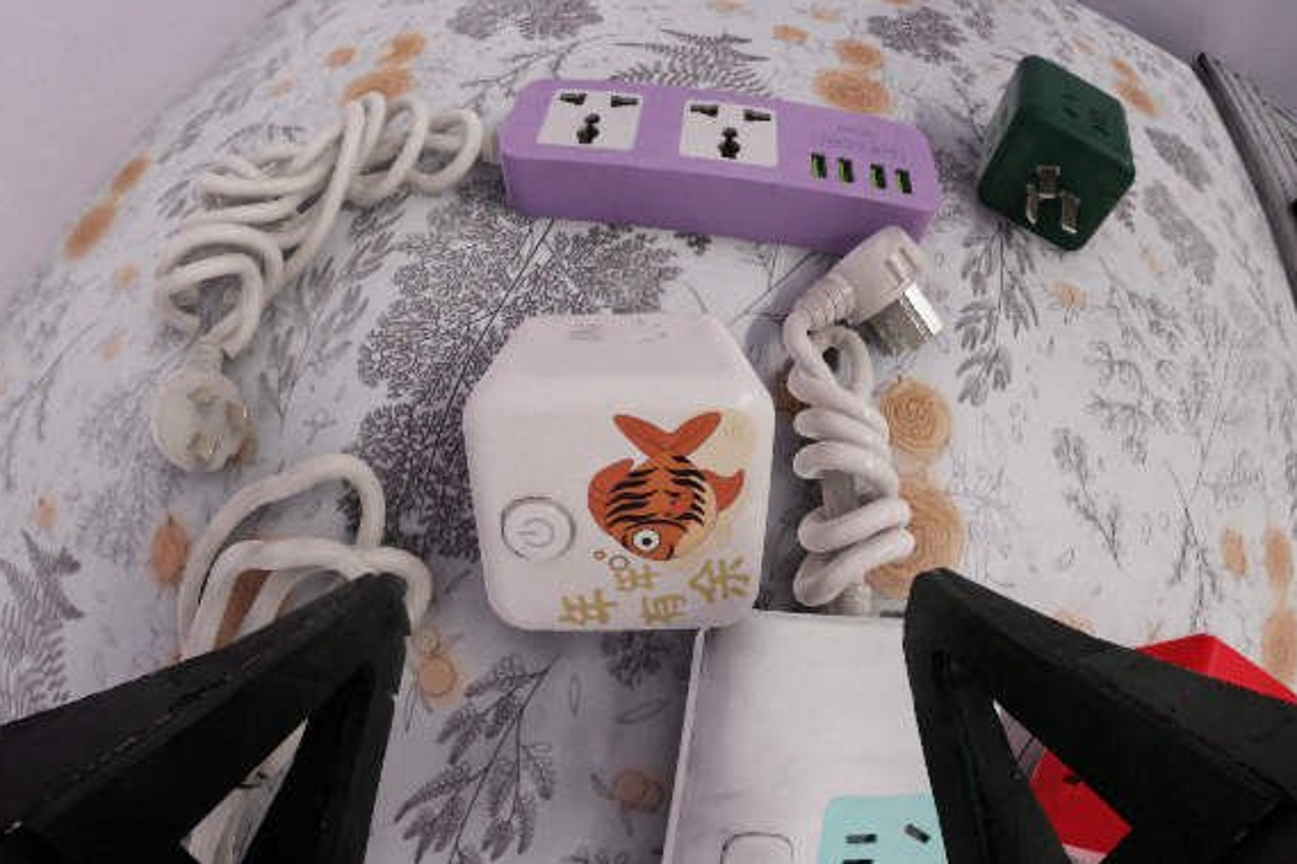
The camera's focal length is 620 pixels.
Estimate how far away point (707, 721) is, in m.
0.12
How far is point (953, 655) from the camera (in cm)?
7.3
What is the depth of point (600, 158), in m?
0.20
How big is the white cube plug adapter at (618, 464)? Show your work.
Actual size ≈ 7.0 cm
Endpoints: (618, 315), (618, 629)
Size in the image = 629 - 315 = 314 px
